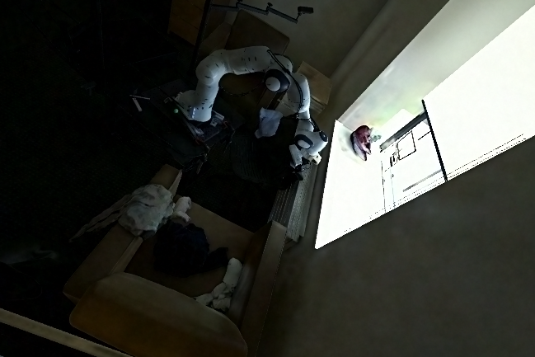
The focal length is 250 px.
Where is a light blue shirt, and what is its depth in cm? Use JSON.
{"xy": [267, 121], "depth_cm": 188.9}
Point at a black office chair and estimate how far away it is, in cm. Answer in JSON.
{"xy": [260, 171], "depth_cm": 190.8}
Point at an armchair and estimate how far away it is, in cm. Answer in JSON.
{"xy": [161, 335], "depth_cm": 79.2}
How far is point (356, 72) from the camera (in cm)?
241.1
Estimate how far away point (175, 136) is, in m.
1.38
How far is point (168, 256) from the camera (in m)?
1.23
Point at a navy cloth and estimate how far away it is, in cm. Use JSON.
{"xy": [175, 242], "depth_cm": 127.4}
